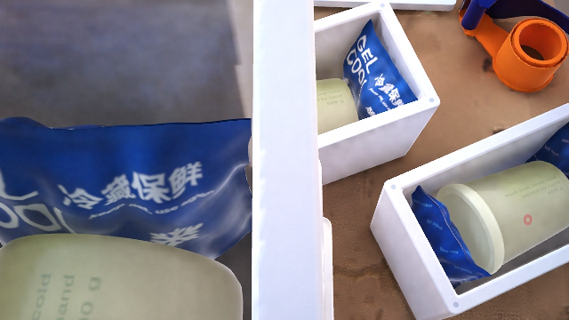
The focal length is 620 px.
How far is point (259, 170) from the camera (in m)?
0.140
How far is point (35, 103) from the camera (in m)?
0.223
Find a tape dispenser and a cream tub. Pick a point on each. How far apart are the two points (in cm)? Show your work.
Tape dispenser: pixel (522, 76), depth ≈ 81.2 cm
Cream tub: pixel (536, 193), depth ≈ 65.7 cm
Difference across the image ≈ 15.1 cm
Depth difference = 81.2 − 65.7 = 15.5 cm
Straight-line distance = √(difference across the image² + depth difference²) = √(15.1² + 15.5²) = 21.6 cm
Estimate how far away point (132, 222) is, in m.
0.198
